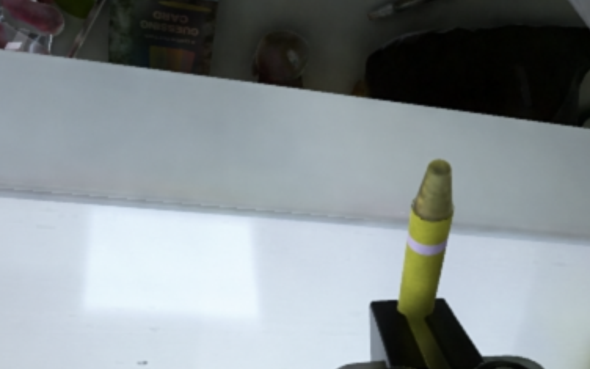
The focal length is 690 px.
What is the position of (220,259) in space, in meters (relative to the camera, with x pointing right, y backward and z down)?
(-0.023, -0.206, 0.023)

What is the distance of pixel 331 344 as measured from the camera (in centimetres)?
24.8

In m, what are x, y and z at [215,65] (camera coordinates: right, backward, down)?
(-0.072, -0.621, -0.107)

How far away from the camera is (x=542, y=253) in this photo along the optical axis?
224 millimetres

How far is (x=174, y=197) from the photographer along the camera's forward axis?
0.189 m

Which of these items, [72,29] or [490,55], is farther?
[490,55]

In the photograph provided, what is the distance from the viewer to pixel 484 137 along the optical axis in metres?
0.250

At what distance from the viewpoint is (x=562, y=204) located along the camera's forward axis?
232 mm

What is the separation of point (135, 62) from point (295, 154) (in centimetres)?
39.5

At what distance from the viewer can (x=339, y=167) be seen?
21.6 cm

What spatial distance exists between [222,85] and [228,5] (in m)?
0.370

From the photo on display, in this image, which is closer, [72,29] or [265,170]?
[265,170]

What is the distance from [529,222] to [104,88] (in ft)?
0.463

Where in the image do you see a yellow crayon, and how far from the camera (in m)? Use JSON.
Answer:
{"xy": [432, 214], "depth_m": 0.128}

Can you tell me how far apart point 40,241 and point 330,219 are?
8.3cm

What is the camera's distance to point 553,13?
62.8 cm

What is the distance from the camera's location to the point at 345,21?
606 millimetres
